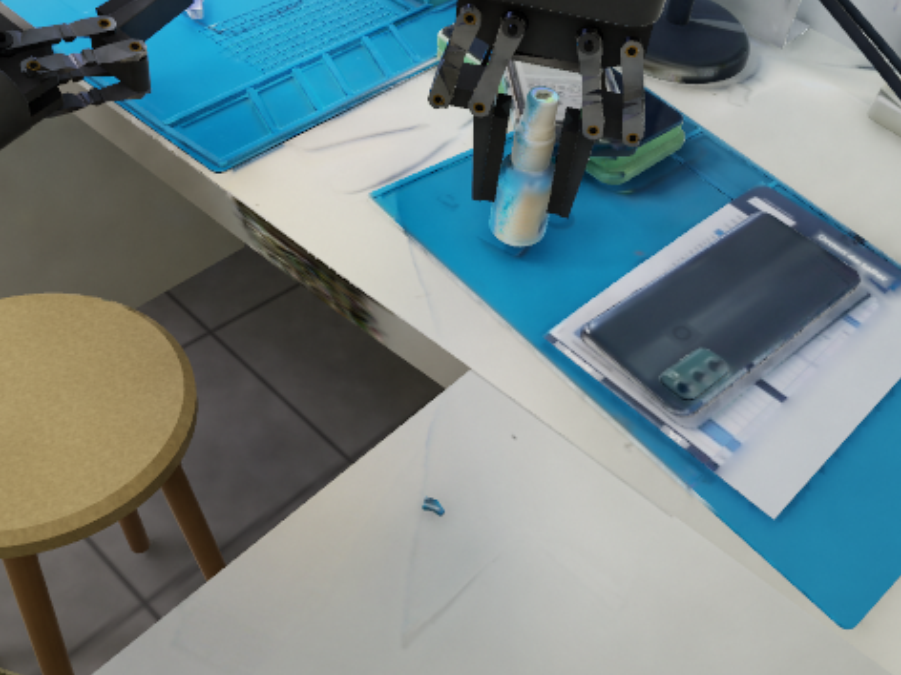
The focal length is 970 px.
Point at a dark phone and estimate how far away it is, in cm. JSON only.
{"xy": [701, 349], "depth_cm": 50.1}
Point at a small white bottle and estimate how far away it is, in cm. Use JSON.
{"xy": [510, 225], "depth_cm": 51.8}
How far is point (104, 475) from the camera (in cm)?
73.8
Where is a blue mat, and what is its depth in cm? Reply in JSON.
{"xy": [848, 515], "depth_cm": 46.0}
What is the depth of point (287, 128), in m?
0.579
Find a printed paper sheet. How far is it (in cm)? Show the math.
Location: (817, 382)
Edges: (660, 249), (866, 414)
Apparent span = sqrt((866 - 660)^2 + (414 - 249)^2) = 264 px
True span ≈ 14.7 cm
Depth = focal length * true span / apparent span = 970 * 14.7 / 264 = 54.0 cm
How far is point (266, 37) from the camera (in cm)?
64.5
